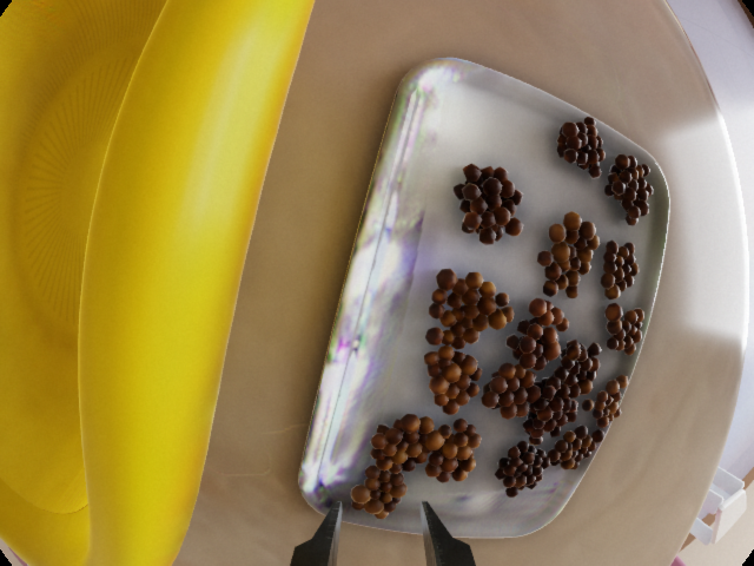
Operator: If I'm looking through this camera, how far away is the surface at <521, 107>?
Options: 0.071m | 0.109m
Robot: 0.109m
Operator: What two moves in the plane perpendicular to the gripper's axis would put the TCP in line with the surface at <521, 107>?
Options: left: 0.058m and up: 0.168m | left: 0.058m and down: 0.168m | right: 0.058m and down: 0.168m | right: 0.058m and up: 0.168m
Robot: right: 0.058m and up: 0.168m
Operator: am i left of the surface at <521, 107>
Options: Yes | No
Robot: Yes
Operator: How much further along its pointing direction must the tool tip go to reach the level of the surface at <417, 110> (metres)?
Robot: 0.011m.
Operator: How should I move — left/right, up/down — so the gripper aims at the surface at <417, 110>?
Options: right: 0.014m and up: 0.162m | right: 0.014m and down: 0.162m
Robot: right: 0.014m and up: 0.162m
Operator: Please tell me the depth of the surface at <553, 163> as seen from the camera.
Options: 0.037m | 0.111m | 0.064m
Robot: 0.111m
